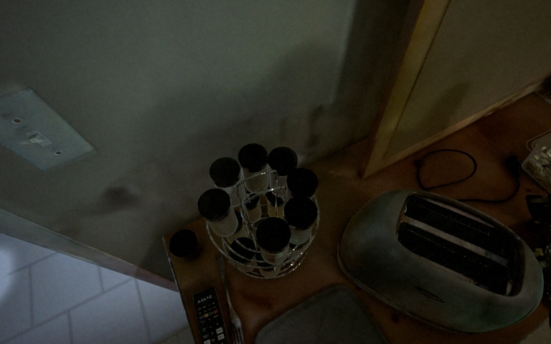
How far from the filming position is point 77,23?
249 mm

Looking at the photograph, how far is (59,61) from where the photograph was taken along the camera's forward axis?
26.5 cm

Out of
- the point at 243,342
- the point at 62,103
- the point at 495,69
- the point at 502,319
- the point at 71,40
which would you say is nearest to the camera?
the point at 71,40

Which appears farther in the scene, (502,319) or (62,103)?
(502,319)

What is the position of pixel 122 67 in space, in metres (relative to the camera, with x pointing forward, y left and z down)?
(0.298, 0.171, -0.117)

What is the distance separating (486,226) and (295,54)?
1.262 feet

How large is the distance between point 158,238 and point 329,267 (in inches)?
15.91

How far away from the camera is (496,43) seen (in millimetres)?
464

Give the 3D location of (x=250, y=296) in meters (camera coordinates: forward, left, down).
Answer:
(0.519, 0.048, 0.242)

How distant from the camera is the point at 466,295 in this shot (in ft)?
1.14

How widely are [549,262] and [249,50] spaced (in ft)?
2.13

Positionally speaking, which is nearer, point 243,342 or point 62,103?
point 62,103

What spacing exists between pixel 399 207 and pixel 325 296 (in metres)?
0.23

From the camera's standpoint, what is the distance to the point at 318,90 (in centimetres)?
49.0

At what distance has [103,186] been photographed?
0.42 meters

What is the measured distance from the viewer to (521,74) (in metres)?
0.62

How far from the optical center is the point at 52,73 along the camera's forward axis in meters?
0.27
